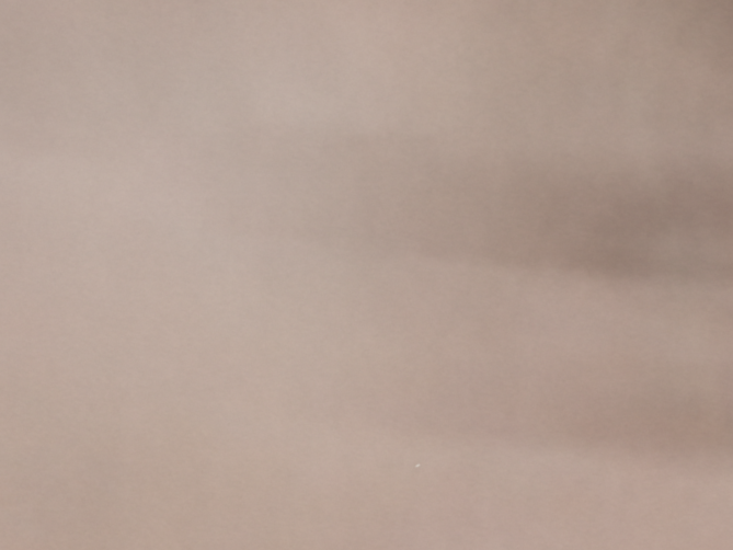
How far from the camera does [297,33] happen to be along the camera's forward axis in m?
0.310

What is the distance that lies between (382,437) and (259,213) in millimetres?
97

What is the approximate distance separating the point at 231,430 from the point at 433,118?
0.447 feet

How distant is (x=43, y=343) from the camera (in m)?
0.339

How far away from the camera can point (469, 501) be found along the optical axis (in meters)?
0.361

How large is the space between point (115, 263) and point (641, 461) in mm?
208

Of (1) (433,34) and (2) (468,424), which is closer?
(1) (433,34)

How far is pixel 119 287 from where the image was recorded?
33.4 cm

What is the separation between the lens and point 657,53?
31.4 centimetres

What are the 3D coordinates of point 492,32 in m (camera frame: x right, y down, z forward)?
(0.041, -0.079, 0.311)

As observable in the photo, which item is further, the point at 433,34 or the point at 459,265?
the point at 459,265

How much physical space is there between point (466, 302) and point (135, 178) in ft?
0.407

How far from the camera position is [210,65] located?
0.312 m

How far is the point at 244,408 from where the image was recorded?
0.348 metres

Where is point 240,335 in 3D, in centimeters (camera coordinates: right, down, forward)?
(-4.6, 2.2, 34.0)

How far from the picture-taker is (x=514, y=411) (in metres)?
0.351

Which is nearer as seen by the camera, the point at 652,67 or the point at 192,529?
the point at 652,67

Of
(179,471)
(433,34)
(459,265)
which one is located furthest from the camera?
(179,471)

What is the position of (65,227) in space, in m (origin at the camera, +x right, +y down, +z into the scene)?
(-0.105, -0.017, 0.327)

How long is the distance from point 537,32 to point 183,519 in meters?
0.221

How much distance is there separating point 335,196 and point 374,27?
5.7cm

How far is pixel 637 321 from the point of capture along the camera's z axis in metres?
0.341

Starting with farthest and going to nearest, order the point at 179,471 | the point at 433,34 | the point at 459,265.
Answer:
1. the point at 179,471
2. the point at 459,265
3. the point at 433,34
